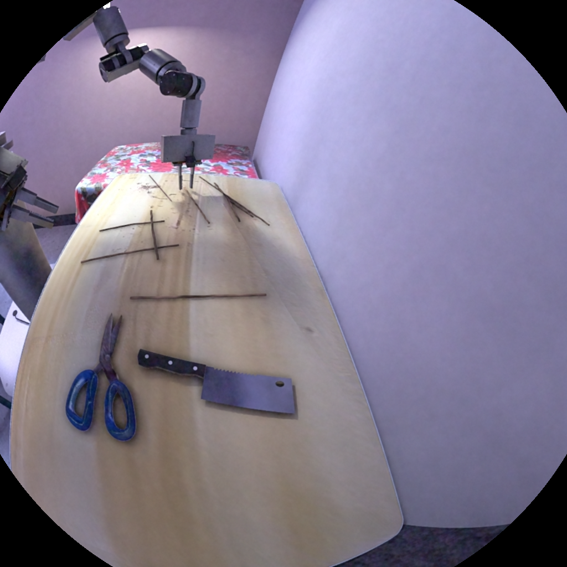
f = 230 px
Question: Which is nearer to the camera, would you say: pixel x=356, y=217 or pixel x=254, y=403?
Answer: pixel x=254, y=403

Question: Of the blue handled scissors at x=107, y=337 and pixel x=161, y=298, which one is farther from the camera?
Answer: pixel x=161, y=298

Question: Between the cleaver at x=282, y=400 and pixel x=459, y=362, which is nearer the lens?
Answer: pixel x=459, y=362

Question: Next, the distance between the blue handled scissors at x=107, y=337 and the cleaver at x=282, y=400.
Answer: 0.276 m

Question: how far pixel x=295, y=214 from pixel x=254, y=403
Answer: 0.547 m

